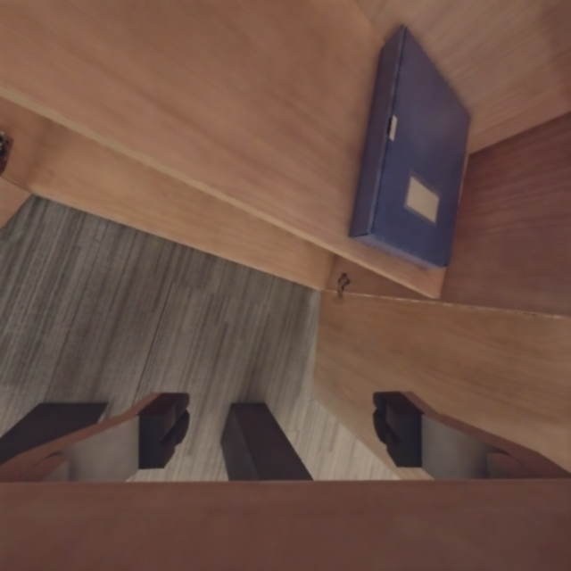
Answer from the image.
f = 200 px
Question: Quick check: fingertips to the blue folder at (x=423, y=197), along the approach axis, how far? I need it in cm.
Answer: 24.5

Question: To get my fingers lined up with the blue folder, which way and how far do I move sideways? I need it in cm. Use signs: + is left.
Answer: -23.6

Question: Which way, and how far, should the hand shift sideways to be centered on the point at (x=70, y=7)? I need it in cm. Count left as positive.
Answer: +17.5

